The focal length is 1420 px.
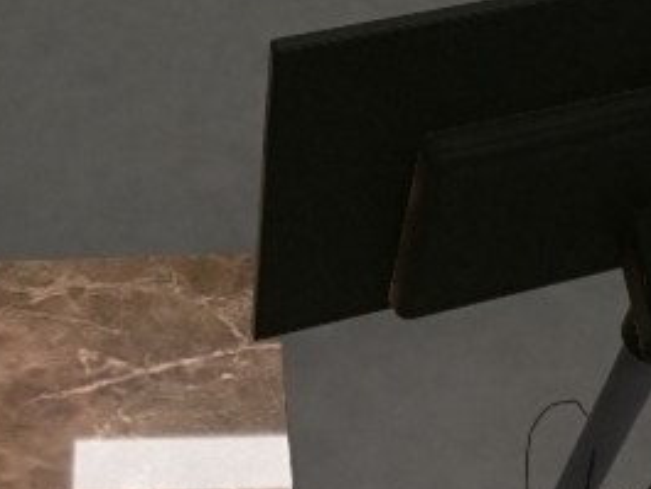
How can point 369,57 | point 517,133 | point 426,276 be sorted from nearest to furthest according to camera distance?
point 369,57, point 517,133, point 426,276

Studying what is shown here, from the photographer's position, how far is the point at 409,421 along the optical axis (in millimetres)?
2102

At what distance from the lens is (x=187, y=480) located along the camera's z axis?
48.10 inches

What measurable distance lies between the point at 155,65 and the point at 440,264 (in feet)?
5.08

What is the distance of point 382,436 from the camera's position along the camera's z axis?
208.5 cm

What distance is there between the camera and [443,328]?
2197 millimetres

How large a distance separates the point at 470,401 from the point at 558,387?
0.461 feet

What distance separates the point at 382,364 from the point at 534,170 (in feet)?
4.10

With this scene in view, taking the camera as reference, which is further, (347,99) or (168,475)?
(168,475)

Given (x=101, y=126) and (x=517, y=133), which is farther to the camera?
(x=101, y=126)

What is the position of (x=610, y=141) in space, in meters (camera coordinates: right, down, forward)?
(0.187, -0.068, 0.925)

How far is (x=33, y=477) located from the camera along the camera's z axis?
3.978ft

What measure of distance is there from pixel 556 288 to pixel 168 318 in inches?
42.26

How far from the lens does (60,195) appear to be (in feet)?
7.49

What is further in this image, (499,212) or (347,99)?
(499,212)

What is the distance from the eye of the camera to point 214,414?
125.9 cm

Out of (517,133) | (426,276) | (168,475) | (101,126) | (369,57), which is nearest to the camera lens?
(369,57)

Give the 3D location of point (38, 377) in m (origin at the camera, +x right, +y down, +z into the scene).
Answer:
(-0.253, 0.117, 1.266)

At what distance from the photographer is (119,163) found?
2.33m

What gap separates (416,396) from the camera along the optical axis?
83.69 inches

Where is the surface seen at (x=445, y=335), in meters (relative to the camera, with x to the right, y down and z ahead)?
(0.186, 0.139, 2.190)

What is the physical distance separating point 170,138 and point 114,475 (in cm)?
120.7

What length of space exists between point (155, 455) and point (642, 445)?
3.530ft
